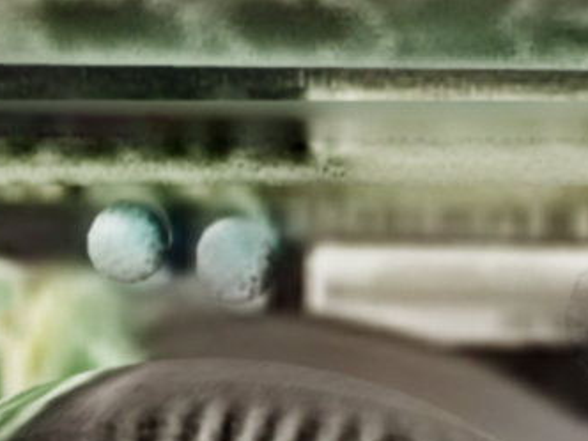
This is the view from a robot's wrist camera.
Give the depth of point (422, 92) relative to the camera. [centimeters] about 7.0 cm
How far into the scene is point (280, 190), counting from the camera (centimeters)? about 9.9 cm
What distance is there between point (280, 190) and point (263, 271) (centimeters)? about 1.0 cm
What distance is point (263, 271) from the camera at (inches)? about 3.6 in
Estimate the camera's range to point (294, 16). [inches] about 3.6 in
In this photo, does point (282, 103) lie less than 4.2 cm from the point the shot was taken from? nope
